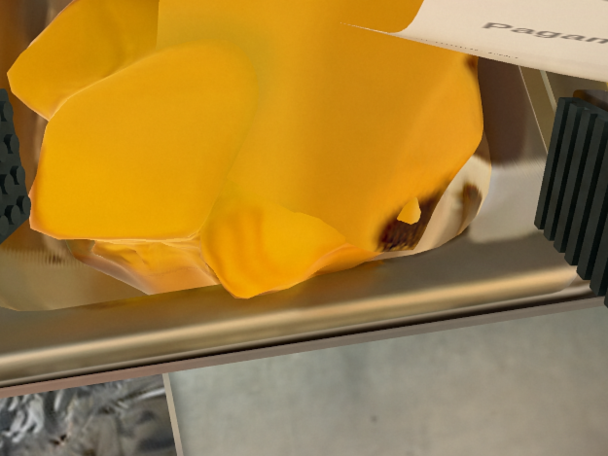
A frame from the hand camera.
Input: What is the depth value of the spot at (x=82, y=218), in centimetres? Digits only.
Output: 12.5
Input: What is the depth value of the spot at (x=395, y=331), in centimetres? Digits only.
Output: 15.0
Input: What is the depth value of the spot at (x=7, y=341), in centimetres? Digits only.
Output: 14.0
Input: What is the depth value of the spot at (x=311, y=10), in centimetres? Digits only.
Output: 14.4
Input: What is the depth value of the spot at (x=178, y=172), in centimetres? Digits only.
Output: 12.8
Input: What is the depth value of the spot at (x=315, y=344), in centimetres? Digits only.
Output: 15.1
